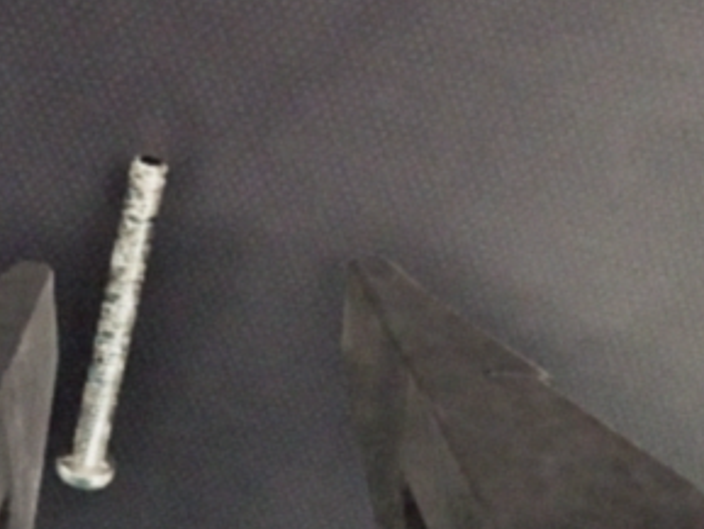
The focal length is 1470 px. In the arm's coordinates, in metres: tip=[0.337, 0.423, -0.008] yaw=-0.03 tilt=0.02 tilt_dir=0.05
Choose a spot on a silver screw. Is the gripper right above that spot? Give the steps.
Silver screw: at (91, 464)
Where the gripper would land: (194, 240)
Offset right in the image ~ -0.012 m
Offset up in the image ~ -0.027 m
Image right, in the arm's axes = (cos(yaw), sin(yaw)) = (cos(-0.03), sin(-0.03)) = (1.000, -0.030)
Image up, in the arm's axes = (-sin(yaw), cos(yaw)) = (0.030, 1.000)
Move = offset right * image right + offset up * image up = -0.012 * (1.000, -0.030) + (-0.027) * (0.030, 1.000) = (-0.013, -0.027) m
New position = tip + move = (0.337, 0.423) + (-0.013, -0.027) = (0.324, 0.396) m
Length of the move = sqrt((-0.013)**2 + (-0.027)**2) = 0.030 m
Lined up (within 0.02 m)? 0.030 >= 0.02, so no
